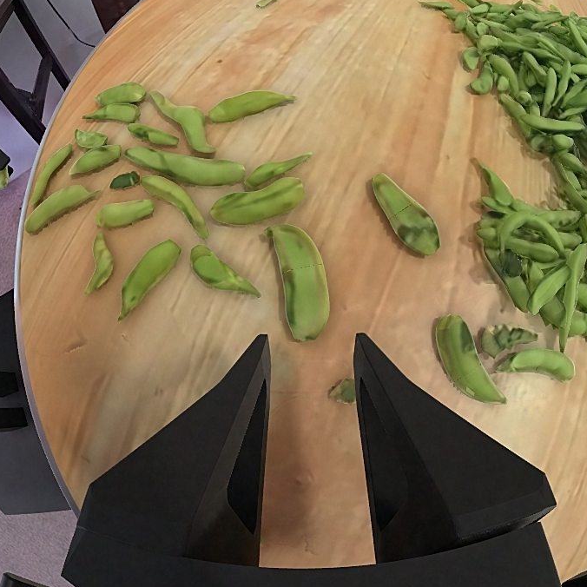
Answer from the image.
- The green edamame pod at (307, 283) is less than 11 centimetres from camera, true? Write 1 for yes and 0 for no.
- 0
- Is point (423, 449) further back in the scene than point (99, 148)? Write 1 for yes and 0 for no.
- 0
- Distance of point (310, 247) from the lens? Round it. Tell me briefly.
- About 16 centimetres from the camera.
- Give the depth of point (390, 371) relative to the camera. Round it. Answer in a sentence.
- The camera is 8 centimetres from point (390, 371).
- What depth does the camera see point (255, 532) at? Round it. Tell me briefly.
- About 8 centimetres.
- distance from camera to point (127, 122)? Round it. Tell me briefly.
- About 19 centimetres.
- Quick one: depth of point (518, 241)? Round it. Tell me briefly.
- Estimated at 15 centimetres.
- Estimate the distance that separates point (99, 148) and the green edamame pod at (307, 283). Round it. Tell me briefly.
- Looks like 16 centimetres.
